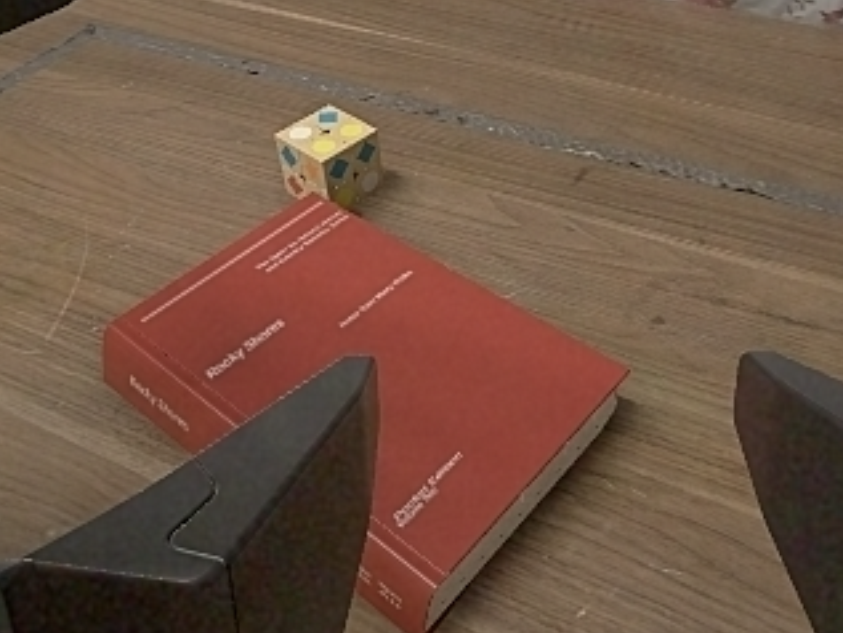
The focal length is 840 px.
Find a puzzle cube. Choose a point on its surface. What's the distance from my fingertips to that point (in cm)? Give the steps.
Where the fingertips would meet: pixel (557, 393), depth ≈ 11.1 cm
Puzzle cube: pixel (339, 147), depth ≈ 55.1 cm
Ahead = object depth − fingertip depth = 55.1 − 11.1 = 44.0 cm
Right of the fingertips ≈ -10.3 cm
Down from the fingertips ≈ -9.4 cm
Distance = √(ahead² + right² + down²) = √(44.0² + (-10.3)² + (-9.4)²) = 46.2 cm
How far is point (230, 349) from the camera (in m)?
0.439
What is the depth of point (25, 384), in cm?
47.3
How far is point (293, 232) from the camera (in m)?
0.507
